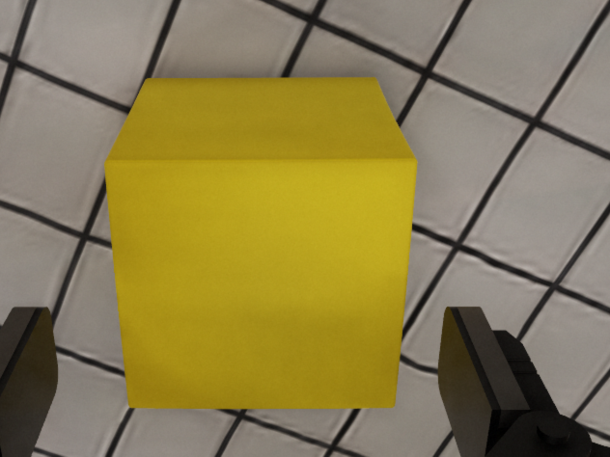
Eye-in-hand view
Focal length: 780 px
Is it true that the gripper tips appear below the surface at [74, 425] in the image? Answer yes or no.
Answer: no
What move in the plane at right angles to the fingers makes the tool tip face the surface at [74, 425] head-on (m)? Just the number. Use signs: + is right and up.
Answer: [-0.068, -0.097]
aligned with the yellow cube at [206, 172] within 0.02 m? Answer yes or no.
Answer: no
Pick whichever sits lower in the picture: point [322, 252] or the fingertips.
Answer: the fingertips
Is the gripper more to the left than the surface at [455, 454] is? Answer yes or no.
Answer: yes
